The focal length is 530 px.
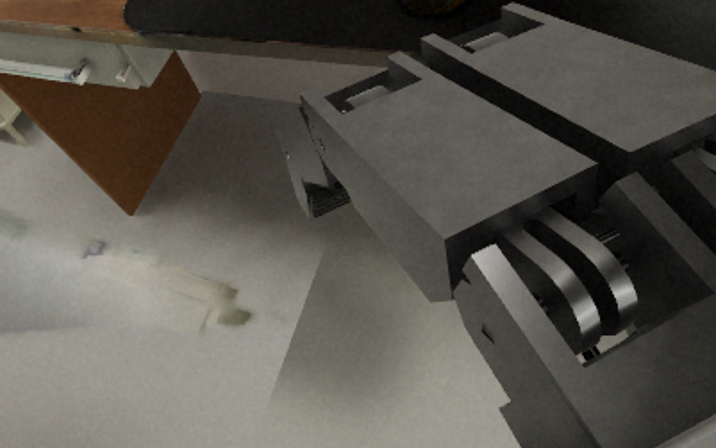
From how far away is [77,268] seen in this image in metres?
1.32

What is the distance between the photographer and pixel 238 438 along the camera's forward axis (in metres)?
1.08

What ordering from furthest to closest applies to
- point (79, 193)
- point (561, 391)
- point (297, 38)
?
point (79, 193), point (297, 38), point (561, 391)

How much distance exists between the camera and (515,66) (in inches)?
3.94

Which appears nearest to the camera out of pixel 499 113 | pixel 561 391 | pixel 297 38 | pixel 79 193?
pixel 561 391

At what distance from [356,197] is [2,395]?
1.42 meters

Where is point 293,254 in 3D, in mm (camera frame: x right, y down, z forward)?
(-161, 66, 1254)

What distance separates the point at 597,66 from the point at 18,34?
0.83m

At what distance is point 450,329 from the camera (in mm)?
1126

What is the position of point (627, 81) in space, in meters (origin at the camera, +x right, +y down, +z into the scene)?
(0.043, -0.024, 0.090)

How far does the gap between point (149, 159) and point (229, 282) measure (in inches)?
17.29

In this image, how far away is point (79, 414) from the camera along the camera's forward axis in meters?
1.14

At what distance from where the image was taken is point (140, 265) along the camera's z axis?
1.30 metres

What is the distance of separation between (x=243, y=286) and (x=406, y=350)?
0.40 meters

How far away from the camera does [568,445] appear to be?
0.211ft

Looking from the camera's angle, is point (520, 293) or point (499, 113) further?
point (499, 113)

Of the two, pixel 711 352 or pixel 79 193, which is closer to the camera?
pixel 711 352

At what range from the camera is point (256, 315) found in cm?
119.5

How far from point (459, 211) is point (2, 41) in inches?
34.94

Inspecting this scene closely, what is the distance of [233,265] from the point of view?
126.2cm

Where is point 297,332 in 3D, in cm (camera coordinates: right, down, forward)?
(-14.0, 22.9, 116.3)
